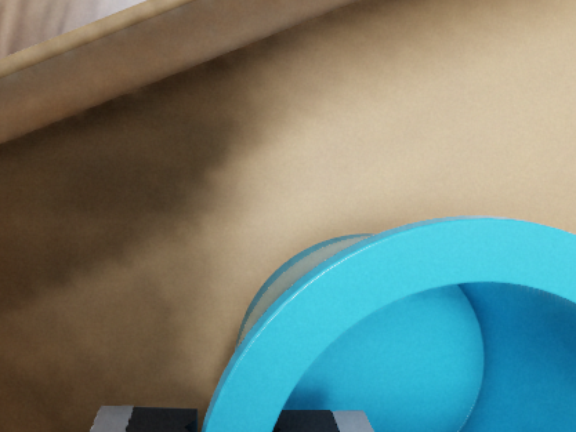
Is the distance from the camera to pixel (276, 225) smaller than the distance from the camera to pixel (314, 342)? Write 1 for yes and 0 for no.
0
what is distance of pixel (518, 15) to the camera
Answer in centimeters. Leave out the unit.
11.8
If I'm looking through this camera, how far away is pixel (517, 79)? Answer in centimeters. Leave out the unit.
12.0
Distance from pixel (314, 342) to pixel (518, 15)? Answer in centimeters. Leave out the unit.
8.5
